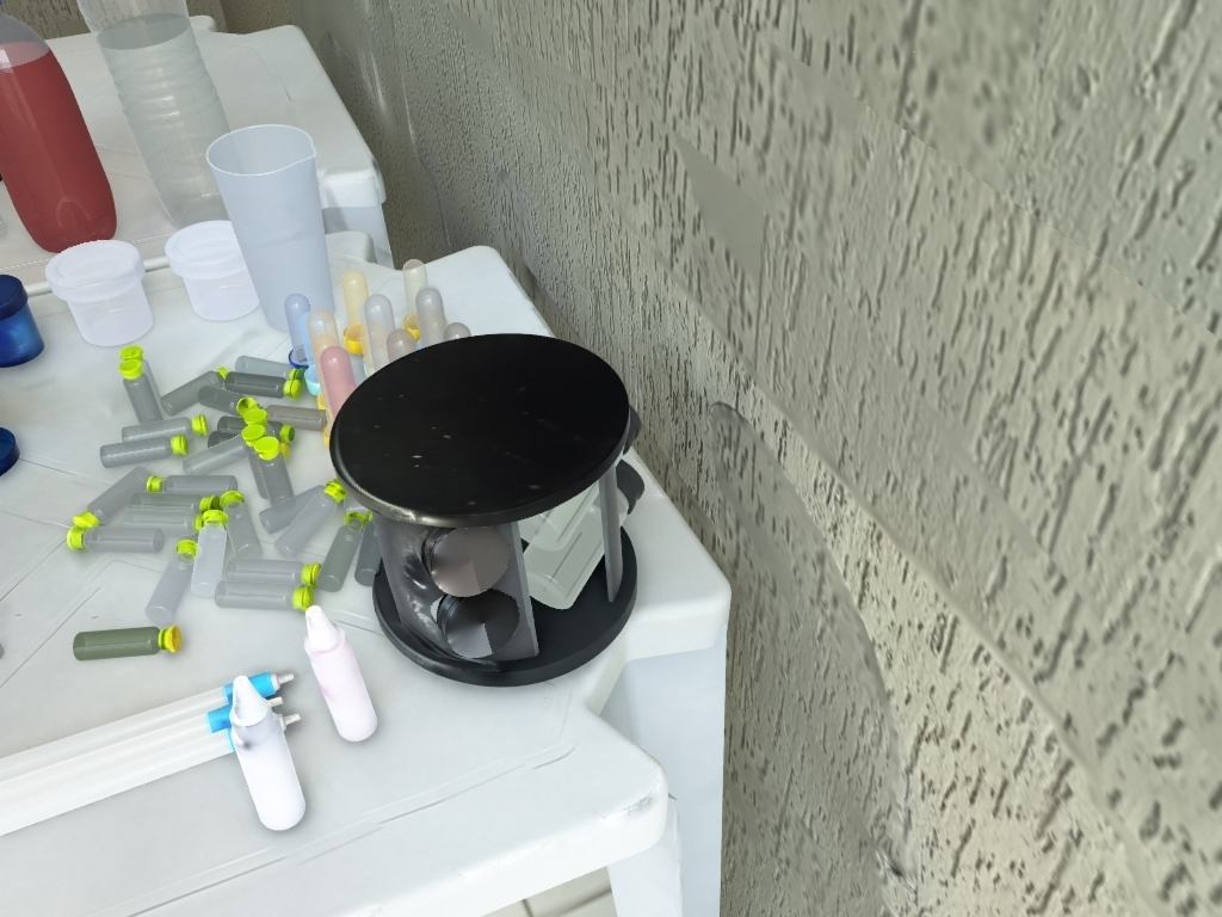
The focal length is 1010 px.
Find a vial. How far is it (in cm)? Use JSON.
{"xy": [310, 516], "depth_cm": 74.0}
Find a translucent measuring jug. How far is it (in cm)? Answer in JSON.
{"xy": [267, 226], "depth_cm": 86.8}
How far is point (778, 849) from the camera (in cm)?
87.2
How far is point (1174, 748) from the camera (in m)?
0.38
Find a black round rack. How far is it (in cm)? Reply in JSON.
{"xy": [461, 435], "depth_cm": 60.8}
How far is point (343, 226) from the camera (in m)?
1.26
